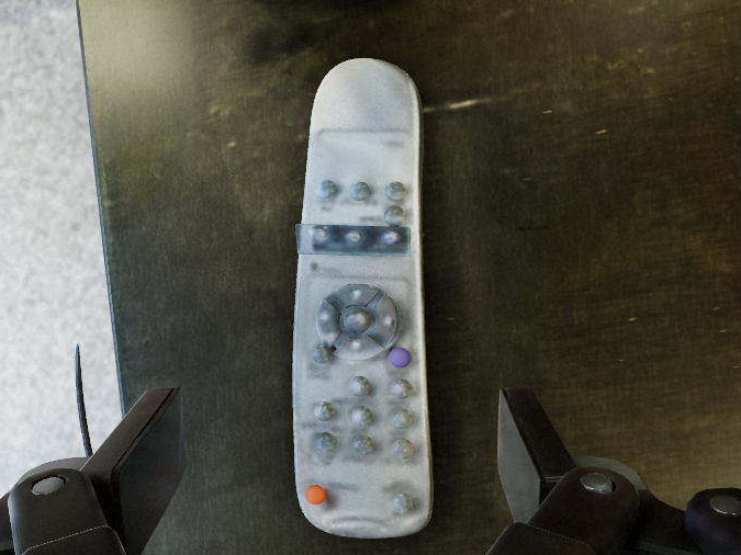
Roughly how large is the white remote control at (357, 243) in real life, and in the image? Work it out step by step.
Physical size ~ 16.5 cm
Opposite edges: (352, 59), (365, 538)
Size in pixels = sqrt((365 - 352)**2 + (538 - 59)**2) = 479 px
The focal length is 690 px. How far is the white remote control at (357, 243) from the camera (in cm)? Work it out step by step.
Depth = focal length * physical size / size in pixels = 690 * 16.5 / 479 = 23.8 cm
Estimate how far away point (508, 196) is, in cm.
25.2
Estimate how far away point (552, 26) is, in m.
0.253
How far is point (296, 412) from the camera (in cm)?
23.9
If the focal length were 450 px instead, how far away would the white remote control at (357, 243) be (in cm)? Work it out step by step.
Depth = focal length * physical size / size in pixels = 450 * 16.5 / 479 = 15.5 cm
